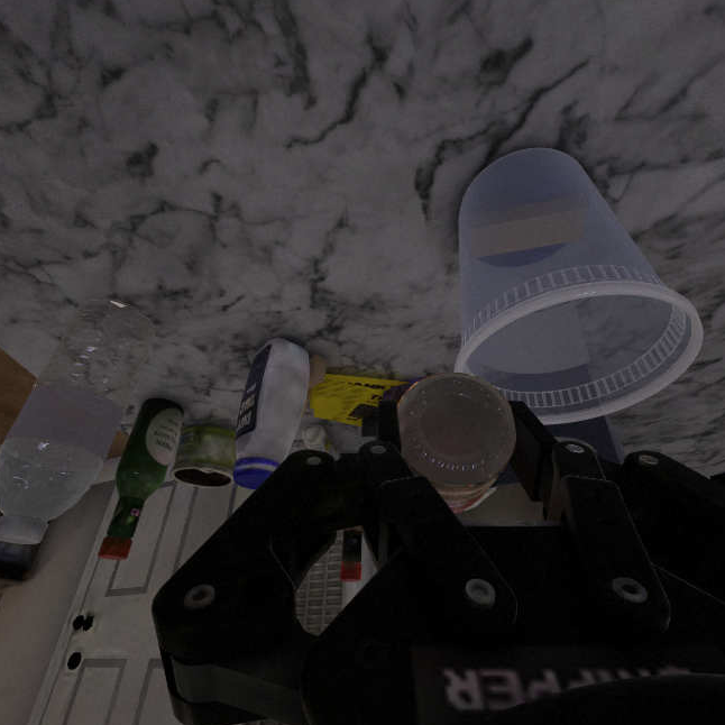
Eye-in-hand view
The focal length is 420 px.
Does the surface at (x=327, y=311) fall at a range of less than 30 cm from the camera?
no
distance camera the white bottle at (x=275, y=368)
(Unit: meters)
approx. 0.384 m
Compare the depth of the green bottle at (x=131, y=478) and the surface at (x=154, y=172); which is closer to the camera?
the surface at (x=154, y=172)
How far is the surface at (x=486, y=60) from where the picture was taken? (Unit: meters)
approx. 0.224 m
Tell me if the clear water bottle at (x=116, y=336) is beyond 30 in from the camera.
no
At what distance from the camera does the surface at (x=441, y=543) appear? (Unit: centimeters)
approx. 8.0 cm
